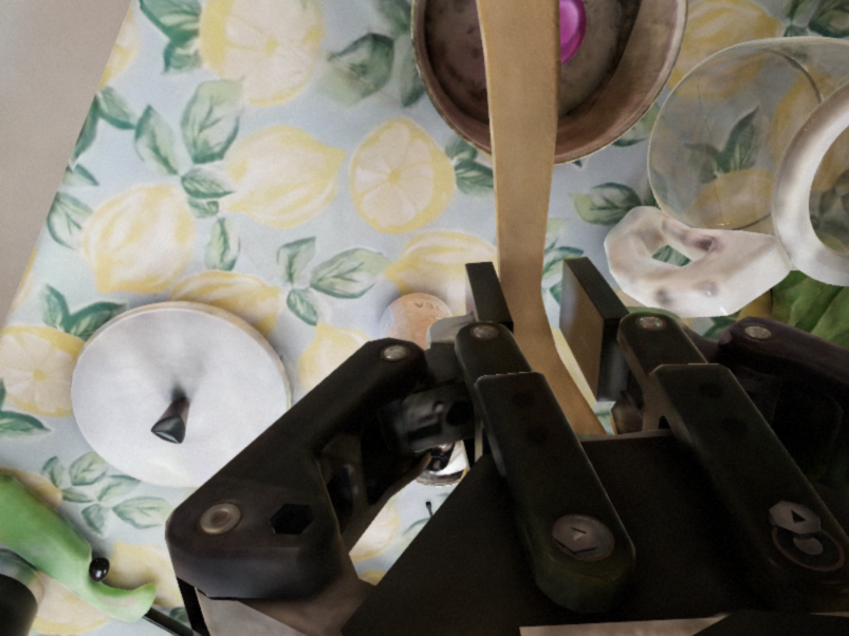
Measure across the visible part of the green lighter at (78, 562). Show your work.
True size ≈ 3.6 cm
Edges: (62, 585), (90, 548)
Size in pixels = √((90 - 62)² + (585 - 548)²) = 46 px
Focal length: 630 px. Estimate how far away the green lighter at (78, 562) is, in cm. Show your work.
Depth = focal length × true size / size in pixels = 630 × 3.6 / 46 = 49.3 cm
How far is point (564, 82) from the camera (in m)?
0.422
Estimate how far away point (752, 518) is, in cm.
7.5
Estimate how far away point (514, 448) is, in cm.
8.9
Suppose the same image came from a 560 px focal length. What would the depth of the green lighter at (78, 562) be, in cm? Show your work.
Depth = focal length × true size / size in pixels = 560 × 3.6 / 46 = 43.8 cm
